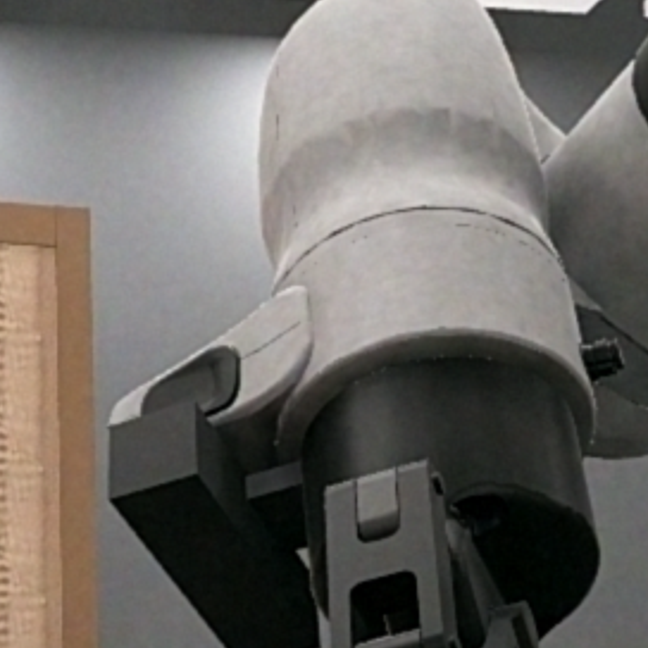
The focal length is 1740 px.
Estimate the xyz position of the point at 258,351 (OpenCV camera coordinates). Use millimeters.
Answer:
(-18, 7, 472)

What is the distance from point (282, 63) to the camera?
0.55 meters

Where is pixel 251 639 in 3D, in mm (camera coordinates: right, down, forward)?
(-21, 91, 495)

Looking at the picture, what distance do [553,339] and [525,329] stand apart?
0.034 feet

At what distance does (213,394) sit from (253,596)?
0.191ft

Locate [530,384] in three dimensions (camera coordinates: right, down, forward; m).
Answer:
(0.053, 0.016, 0.450)

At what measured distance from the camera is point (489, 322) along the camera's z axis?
1.473ft

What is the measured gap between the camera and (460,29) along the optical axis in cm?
54.2

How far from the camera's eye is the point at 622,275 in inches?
20.66

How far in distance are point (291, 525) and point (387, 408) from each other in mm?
61

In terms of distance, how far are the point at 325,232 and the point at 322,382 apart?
50 mm

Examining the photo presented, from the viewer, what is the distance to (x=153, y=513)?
44.9 cm

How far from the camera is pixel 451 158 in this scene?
498 millimetres

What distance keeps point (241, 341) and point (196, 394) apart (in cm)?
1.9

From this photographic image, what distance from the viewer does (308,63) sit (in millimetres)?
537

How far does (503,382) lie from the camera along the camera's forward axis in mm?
445

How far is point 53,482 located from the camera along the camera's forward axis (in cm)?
151.4
